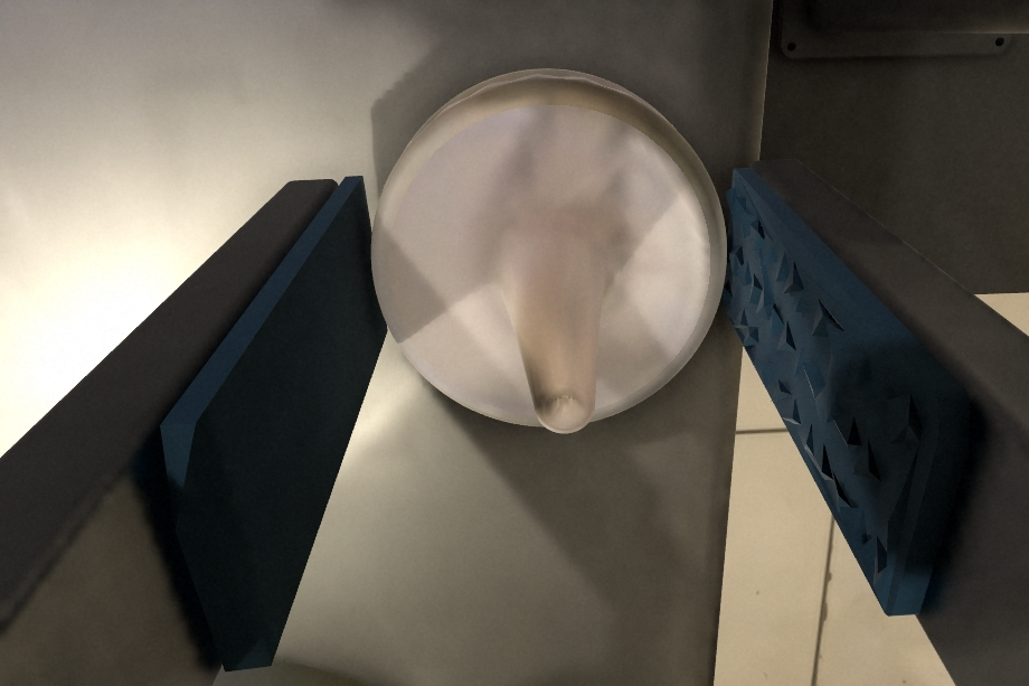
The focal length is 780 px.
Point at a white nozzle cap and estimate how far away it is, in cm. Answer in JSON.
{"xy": [610, 215], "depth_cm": 8.7}
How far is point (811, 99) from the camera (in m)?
0.61
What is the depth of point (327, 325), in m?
0.07
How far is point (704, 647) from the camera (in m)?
0.14
